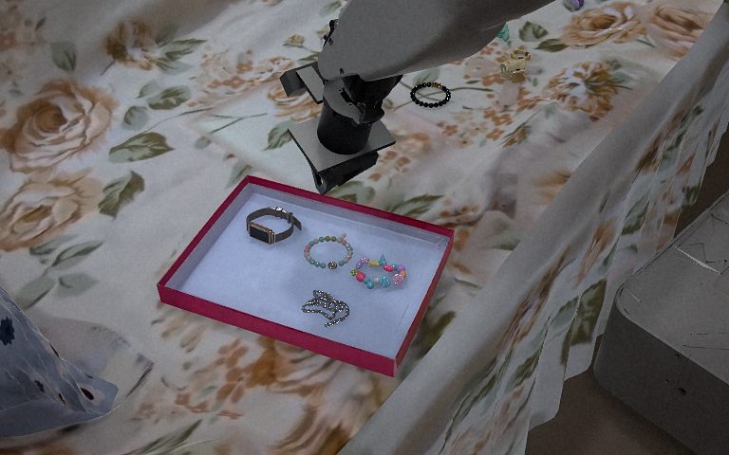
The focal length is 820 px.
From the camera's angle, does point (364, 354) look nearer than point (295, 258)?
Yes

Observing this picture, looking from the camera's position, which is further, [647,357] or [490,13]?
[647,357]

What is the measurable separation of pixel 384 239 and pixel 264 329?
0.206 meters

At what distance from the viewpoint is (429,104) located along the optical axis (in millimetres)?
1239

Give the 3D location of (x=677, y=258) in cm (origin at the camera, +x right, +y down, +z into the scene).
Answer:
(51.9, 5.1, 136.4)

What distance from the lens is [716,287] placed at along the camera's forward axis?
1.314 m

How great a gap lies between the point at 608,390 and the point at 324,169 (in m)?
0.771

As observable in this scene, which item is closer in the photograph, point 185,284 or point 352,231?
point 185,284

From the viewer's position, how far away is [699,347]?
1228mm

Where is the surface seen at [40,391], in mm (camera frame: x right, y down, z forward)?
(-290, 147, 735)

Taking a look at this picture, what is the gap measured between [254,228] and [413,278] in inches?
8.15

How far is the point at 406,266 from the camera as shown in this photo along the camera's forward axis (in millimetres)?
1002

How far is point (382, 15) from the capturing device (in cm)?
69.5

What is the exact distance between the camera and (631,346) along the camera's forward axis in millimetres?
1296

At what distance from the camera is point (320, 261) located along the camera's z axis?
1010 mm

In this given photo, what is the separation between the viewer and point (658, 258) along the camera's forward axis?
136.4cm

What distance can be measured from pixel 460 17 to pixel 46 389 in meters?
0.493

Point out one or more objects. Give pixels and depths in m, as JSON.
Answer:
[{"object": "pastel bead bracelet", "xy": [307, 255], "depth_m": 1.008}, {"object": "colourful chunky bead bracelet", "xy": [397, 279], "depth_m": 0.966}, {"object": "silver chain necklace", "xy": [327, 299], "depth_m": 0.957}, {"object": "black bead bracelet", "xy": [439, 104], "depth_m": 1.242}]
